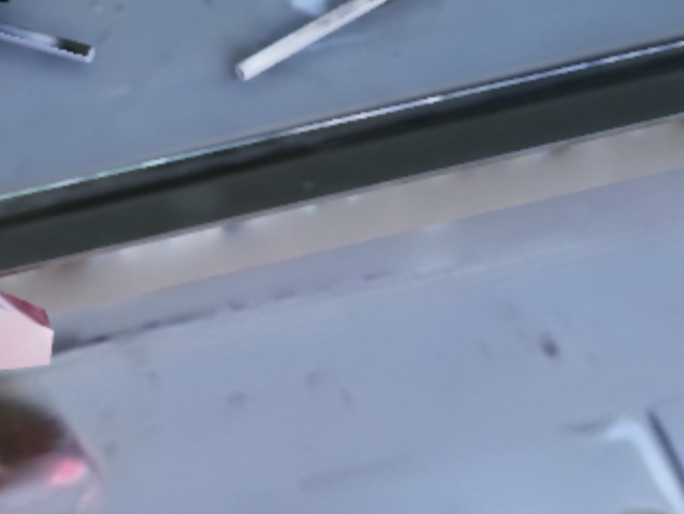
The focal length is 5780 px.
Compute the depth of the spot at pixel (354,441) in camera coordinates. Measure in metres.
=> The spot at pixel (354,441) appears at a camera distance of 1.5 meters.
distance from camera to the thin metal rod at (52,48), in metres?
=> The camera depth at the thin metal rod at (52,48) is 1.6 meters.
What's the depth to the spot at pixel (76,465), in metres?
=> In this image, the depth of the spot at pixel (76,465) is roughly 1.5 meters.
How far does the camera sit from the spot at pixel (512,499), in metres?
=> The distance from the camera to the spot at pixel (512,499) comes out to 1.4 meters.
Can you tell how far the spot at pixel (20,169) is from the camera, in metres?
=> The spot at pixel (20,169) appears at a camera distance of 1.5 meters.
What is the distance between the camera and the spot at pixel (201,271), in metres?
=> From the lens, the spot at pixel (201,271) is about 1.5 meters away.
